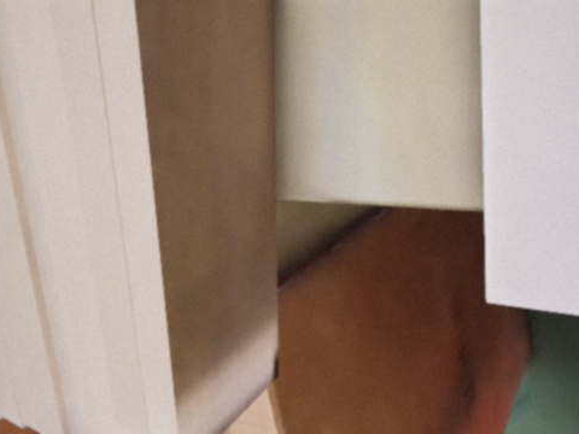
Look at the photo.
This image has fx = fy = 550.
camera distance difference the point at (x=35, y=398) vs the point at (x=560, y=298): 0.066 m
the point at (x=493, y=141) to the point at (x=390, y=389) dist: 0.364 m
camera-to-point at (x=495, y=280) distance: 0.124 m
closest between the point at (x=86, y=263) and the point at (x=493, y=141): The point at (x=493, y=141)
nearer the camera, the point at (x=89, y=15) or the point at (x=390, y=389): The point at (x=89, y=15)
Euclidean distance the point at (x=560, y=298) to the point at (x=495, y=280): 0.014 m
